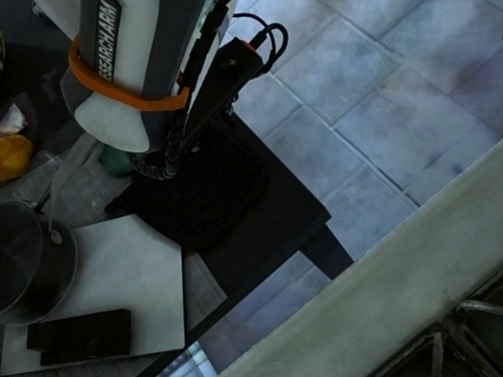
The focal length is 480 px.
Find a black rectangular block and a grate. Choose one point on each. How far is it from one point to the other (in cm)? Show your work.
Black rectangular block: at (84, 340), depth ≈ 63.7 cm
Grate: at (438, 348), depth ≈ 33.1 cm
Gap in the image plane ≈ 36.4 cm
Depth gap = 63.7 − 33.1 = 30.6 cm
Distance = √(gap in the image plane² + depth gap²) = √(36.4² + 30.6²) = 47.6 cm
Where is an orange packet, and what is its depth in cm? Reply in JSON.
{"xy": [14, 161], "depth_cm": 79.3}
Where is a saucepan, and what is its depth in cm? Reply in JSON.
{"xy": [30, 258], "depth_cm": 74.4}
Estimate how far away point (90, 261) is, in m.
0.704
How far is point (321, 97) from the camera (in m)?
1.548
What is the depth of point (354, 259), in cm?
132.3
